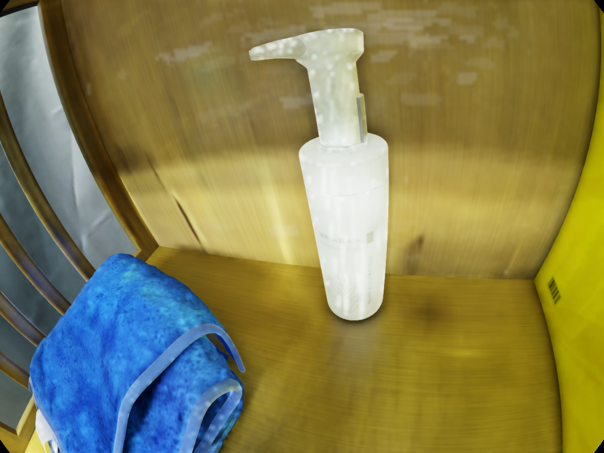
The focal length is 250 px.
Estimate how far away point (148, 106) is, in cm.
18.7
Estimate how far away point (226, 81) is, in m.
0.157
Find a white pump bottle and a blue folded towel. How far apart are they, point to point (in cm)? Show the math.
White pump bottle: at (357, 258), depth: about 15.2 cm
Blue folded towel: at (139, 361), depth: about 9.9 cm
Offset across the image: about 12.7 cm
Depth offset = 15.2 - 9.9 = 5.3 cm
Distance = sqrt(offset across the image^2 + depth offset^2) = sqrt(12.7^2 + 5.3^2) = 13.8 cm
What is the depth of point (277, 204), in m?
0.218
